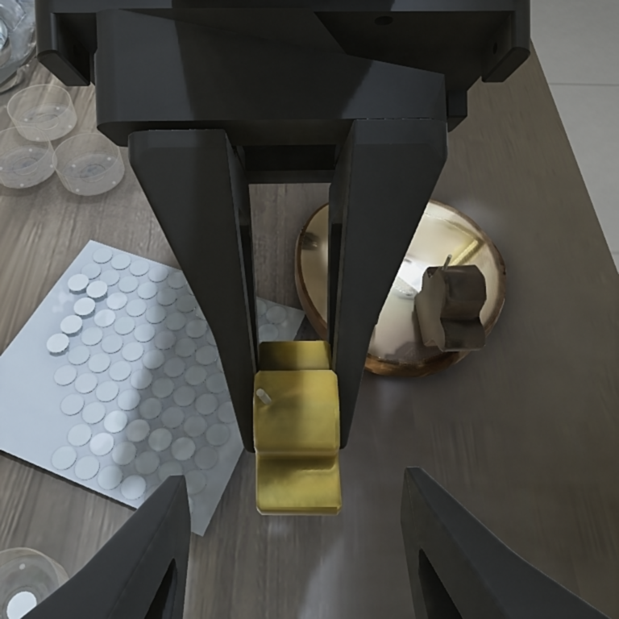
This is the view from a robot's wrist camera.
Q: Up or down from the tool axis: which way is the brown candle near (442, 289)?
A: In the tool frame, the vertical direction toward the brown candle near (442, 289) is down.
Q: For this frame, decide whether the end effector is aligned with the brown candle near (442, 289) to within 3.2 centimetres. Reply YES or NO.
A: NO
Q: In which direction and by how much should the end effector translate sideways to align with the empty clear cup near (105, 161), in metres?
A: Roughly 0.106 metres to the left for the empty clear cup near (105, 161).
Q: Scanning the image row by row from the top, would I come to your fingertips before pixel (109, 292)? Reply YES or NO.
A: NO.
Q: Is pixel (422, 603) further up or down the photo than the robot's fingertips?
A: Pixel (422, 603) is further down in the photo.
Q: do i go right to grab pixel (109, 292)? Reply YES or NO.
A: NO
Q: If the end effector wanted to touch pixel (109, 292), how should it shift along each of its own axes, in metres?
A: Using the gripper's own axes, the move from the fingertips to pixel (109, 292) is 0.090 metres to the left, 0.038 metres down and 0.180 metres forward.
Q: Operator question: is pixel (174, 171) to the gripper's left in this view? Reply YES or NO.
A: YES
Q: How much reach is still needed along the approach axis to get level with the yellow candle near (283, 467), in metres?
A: 0.014 metres.
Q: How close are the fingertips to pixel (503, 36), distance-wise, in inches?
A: Approximately 4.1 inches.
